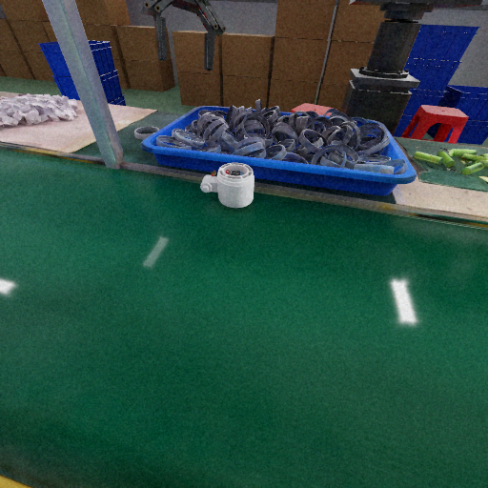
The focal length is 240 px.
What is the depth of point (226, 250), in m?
0.309
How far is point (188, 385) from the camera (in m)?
0.195
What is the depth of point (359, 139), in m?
0.463
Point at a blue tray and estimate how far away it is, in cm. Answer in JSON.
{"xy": [294, 172], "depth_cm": 40.1}
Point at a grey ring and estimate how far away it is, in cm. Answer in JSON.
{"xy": [194, 137], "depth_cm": 50.2}
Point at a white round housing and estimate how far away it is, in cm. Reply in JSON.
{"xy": [234, 188], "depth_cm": 34.7}
